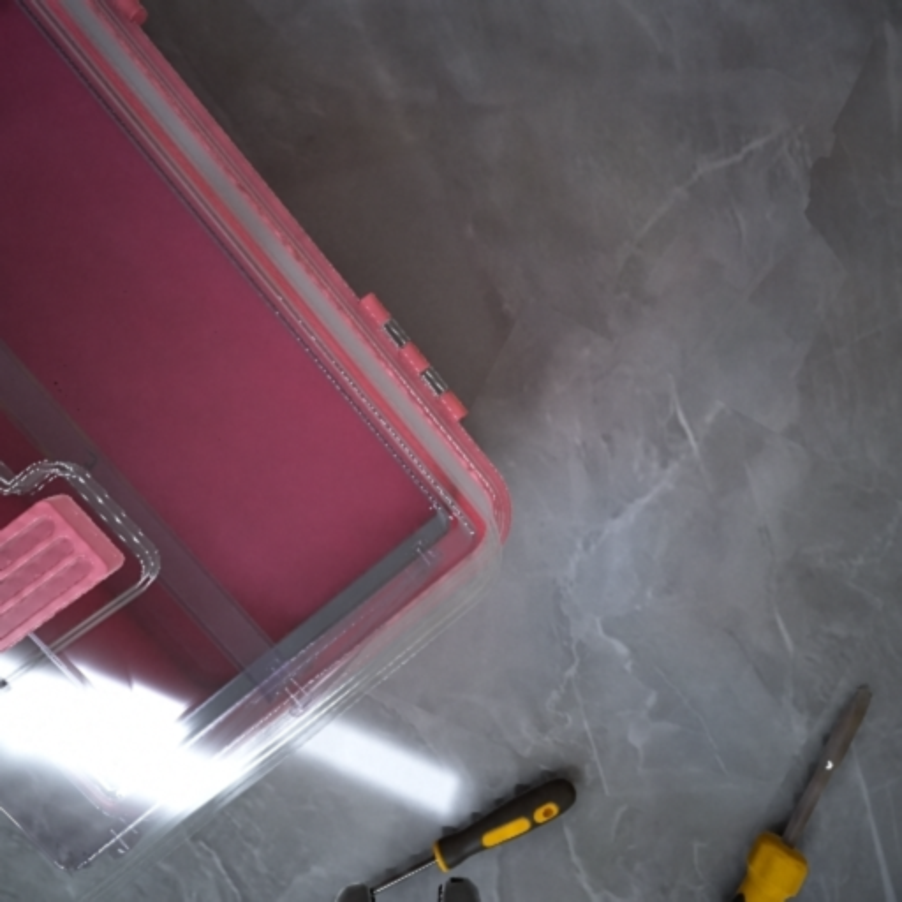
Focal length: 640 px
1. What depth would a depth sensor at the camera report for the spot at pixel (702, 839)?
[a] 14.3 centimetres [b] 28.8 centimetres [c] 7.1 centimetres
b
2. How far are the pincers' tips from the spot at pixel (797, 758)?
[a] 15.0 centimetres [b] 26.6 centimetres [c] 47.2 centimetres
b
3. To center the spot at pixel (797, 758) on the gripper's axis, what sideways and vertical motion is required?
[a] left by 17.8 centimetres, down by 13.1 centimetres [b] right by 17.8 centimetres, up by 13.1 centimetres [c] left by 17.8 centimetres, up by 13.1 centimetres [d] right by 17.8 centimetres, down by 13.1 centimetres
d
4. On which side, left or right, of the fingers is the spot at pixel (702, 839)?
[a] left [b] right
b
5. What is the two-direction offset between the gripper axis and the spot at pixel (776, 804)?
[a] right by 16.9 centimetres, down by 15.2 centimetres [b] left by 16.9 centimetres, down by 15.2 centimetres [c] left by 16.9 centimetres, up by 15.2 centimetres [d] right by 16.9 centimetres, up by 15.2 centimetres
a
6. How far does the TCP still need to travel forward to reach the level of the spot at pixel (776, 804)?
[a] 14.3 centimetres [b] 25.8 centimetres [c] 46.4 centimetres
a
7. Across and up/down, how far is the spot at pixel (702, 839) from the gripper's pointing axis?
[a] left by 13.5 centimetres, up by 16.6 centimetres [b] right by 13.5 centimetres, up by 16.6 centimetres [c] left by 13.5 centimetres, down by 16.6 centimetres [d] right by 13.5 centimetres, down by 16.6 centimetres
d
